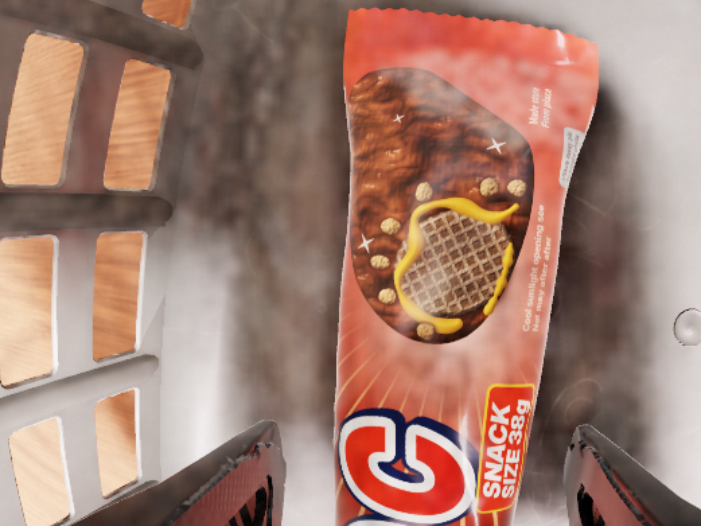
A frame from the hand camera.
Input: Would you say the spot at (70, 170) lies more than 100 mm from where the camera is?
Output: nope
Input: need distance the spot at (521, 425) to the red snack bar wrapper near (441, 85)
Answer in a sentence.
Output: They're about 63 mm apart.
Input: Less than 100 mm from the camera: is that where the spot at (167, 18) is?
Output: nope
